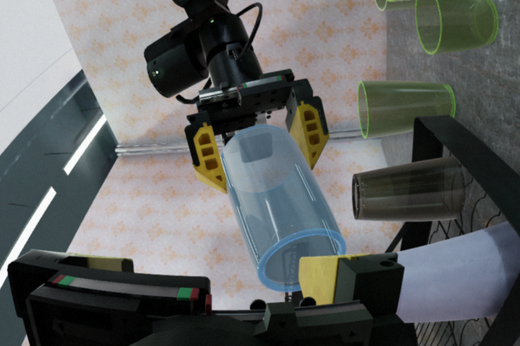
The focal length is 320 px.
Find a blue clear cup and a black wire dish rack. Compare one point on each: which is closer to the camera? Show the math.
Blue clear cup: at (275, 247), depth: about 18.6 cm
Black wire dish rack: at (481, 160), depth: about 23.1 cm
Depths: 18.6 < 23.1
Closer: blue clear cup
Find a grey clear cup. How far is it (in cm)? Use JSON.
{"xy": [389, 195], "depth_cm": 33.5}
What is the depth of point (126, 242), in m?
0.83
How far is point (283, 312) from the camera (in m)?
0.07
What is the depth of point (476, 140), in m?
0.27
